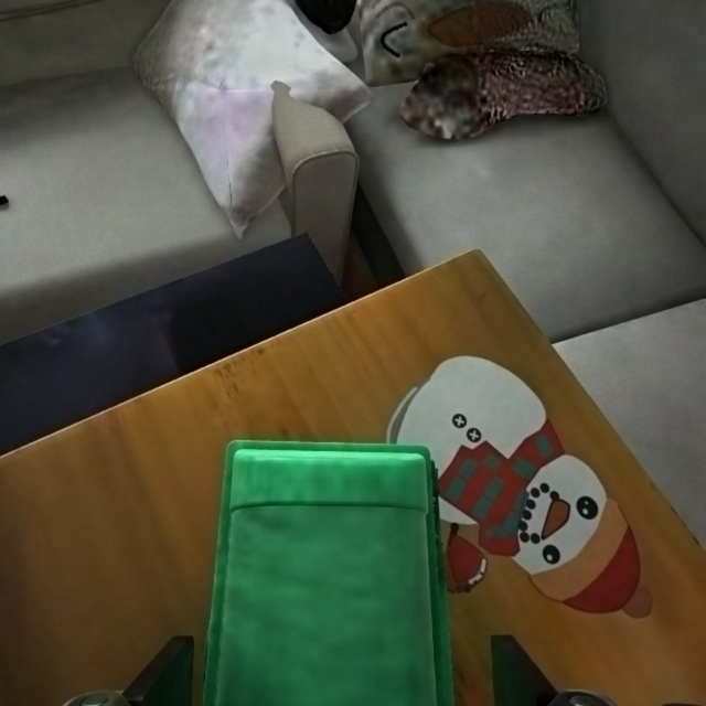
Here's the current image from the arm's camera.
The picture puts the spot at (172, 46) at a depth of 105.6 cm.
From the viewpoint of this photo, the white pillow near (196, 75) is 103.4 cm away.
In this image, the depth of the reddish-brown cushion near (466, 107) is roughly 105.9 cm.
